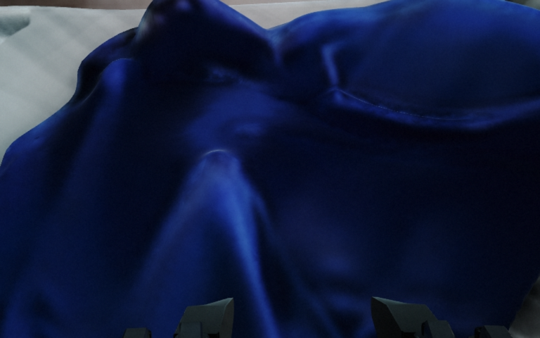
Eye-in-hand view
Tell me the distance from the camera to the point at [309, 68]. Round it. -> 37 centimetres
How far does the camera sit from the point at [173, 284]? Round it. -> 26 centimetres
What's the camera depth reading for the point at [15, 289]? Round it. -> 31 centimetres
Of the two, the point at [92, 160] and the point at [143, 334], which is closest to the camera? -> the point at [143, 334]
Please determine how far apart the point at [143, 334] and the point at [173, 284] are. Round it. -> 12 centimetres
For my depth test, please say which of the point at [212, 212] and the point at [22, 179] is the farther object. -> the point at [22, 179]
